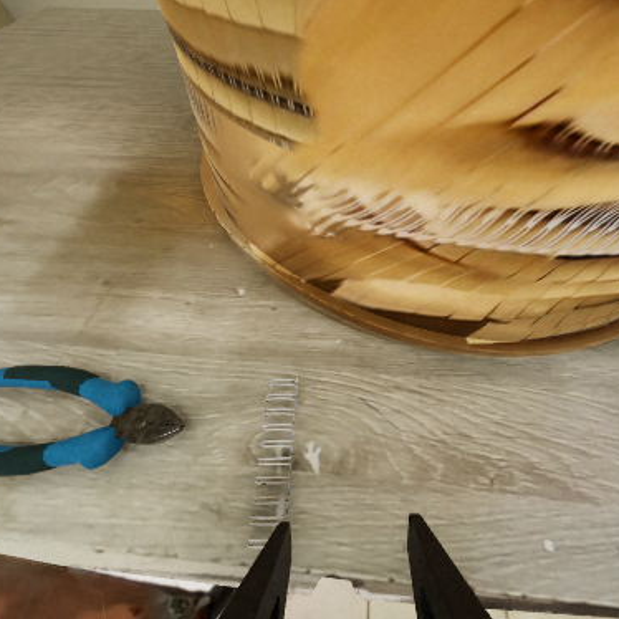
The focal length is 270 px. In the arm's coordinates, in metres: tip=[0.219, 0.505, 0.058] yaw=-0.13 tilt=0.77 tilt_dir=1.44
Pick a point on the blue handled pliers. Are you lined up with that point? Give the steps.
Blue handled pliers: at (123, 406)
Where the gripper would land if lowered vertically: (348, 503)
Offset right in the picture ≈ -0.126 m
Offset up in the picture ≈ 0.046 m
Picture right, in the arm's axes = (cos(yaw), sin(yaw)) = (cos(-0.13), sin(-0.13)) = (0.992, -0.130)
Picture up, in the arm's axes = (-sin(yaw), cos(yaw)) = (0.130, 0.992)
Move = offset right × picture right + offset up × picture up = -0.126 × (0.992, -0.130) + 0.046 × (0.130, 0.992) = (-0.119, 0.062) m
Target = tip + move = (0.219, 0.505) + (-0.119, 0.062) = (0.100, 0.567) m
Length of the move = √((-0.119)² + 0.062²) = 0.134 m
Lined up (within 0.02 m)? 0.134 ≥ 0.02, so no
